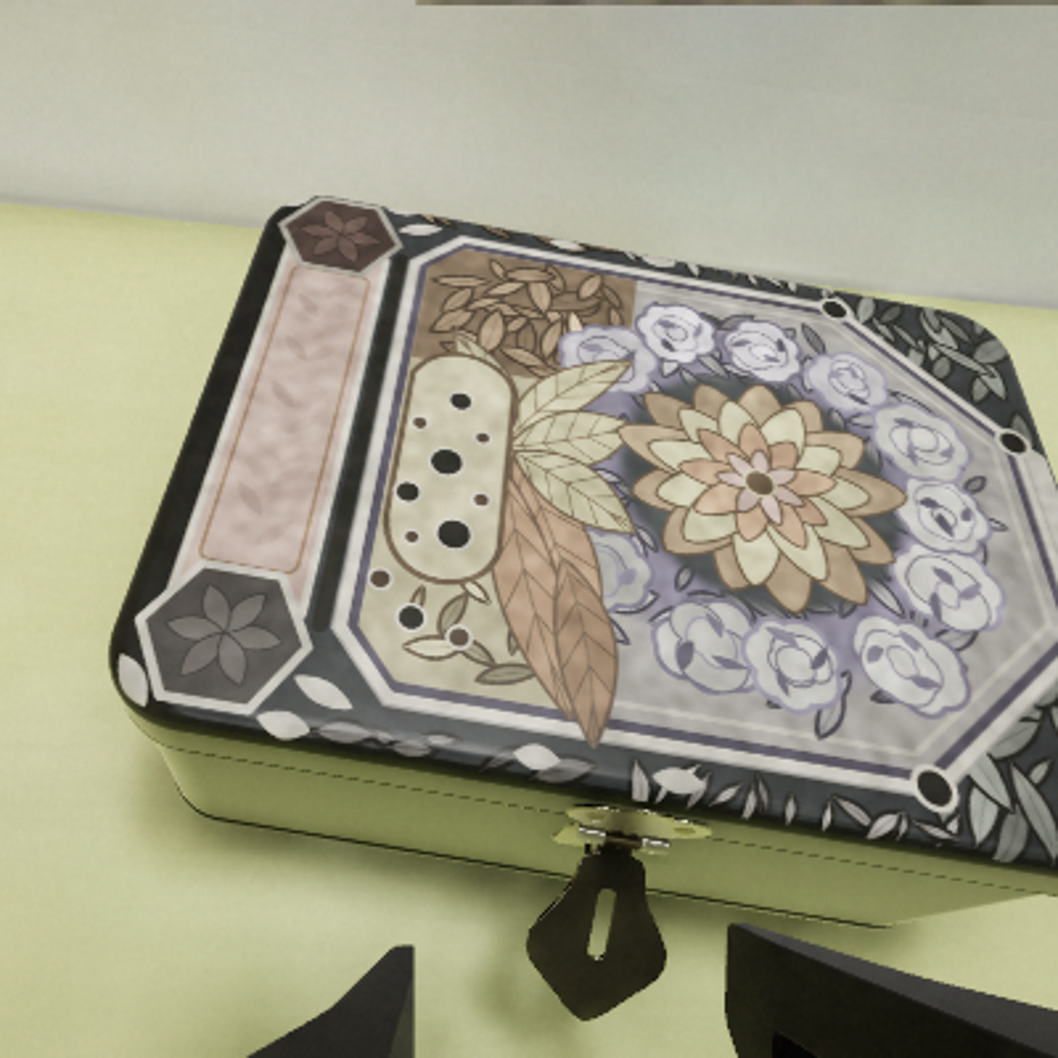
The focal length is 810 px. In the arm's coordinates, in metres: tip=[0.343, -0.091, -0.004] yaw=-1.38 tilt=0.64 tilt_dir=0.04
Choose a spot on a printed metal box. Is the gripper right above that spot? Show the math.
Printed metal box: at (562, 575)
Where the gripper would land: (487, 998)
Error right in the image ≈ 0.002 m
Error up in the image ≈ 0.060 m
Image right, in the arm's axes = (cos(yaw), sin(yaw)) = (cos(-1.38), sin(-1.38)) = (0.190, -0.982)
Image up, in the arm's axes = (-sin(yaw), cos(yaw)) = (0.982, 0.190)
Move = error right × image right + error up × image up = 0.002 × (0.190, -0.982) + 0.060 × (0.982, 0.190) = (0.059, 0.009) m
Goal = tip + move = (0.343, -0.091) + (0.059, 0.009) = (0.402, -0.082) m
Distance to move = √(0.059² + 0.009²) = 0.060 m
Lined up (within 0.02 m)? 0.060 ≥ 0.02, so no
